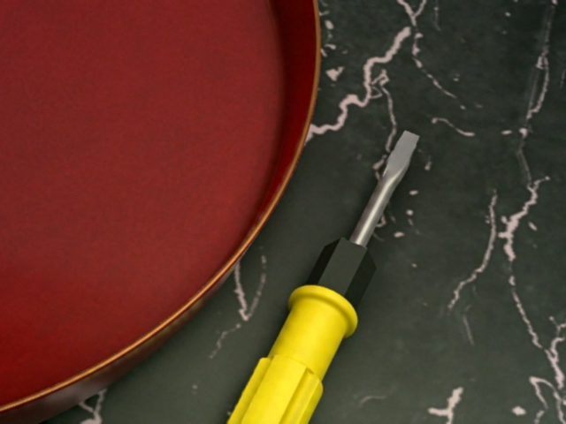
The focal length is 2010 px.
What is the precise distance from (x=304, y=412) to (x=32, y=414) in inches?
2.84

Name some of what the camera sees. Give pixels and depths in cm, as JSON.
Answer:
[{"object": "yellow screwdriver", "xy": [315, 311], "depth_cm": 55.2}]

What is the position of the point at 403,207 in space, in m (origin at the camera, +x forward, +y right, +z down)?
(0.599, 0.036, -0.001)

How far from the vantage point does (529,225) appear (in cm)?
60.1

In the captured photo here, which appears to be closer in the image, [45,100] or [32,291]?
[32,291]

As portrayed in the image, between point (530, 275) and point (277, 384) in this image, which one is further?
point (530, 275)

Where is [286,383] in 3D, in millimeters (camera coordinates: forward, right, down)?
(535, 1, 46)

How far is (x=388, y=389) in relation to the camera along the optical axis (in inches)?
22.05

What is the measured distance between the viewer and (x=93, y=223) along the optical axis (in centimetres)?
57.5

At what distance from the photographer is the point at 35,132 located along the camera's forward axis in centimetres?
59.2

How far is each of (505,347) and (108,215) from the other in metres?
0.120

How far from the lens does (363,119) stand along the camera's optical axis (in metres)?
0.617

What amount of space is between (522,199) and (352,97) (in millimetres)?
62

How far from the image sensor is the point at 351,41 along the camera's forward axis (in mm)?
636

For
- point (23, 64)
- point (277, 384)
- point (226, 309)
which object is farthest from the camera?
point (23, 64)

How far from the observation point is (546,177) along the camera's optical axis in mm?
613

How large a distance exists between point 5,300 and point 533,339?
15.1 cm

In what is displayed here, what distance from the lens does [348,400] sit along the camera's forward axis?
556 millimetres
